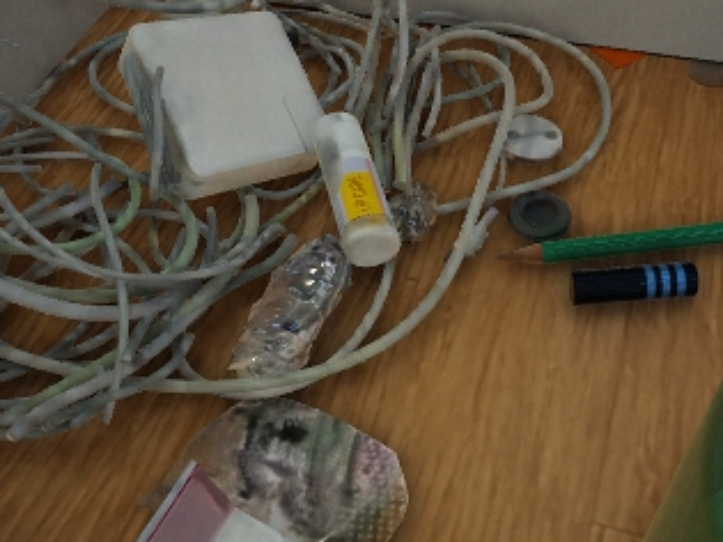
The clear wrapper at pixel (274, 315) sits 30 centimetres from the camera.
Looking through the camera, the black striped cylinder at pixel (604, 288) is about 30 centimetres away.
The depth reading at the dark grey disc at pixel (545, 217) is 34 centimetres.
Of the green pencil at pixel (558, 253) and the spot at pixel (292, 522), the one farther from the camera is the green pencil at pixel (558, 253).
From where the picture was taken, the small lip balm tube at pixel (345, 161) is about 33 centimetres away.
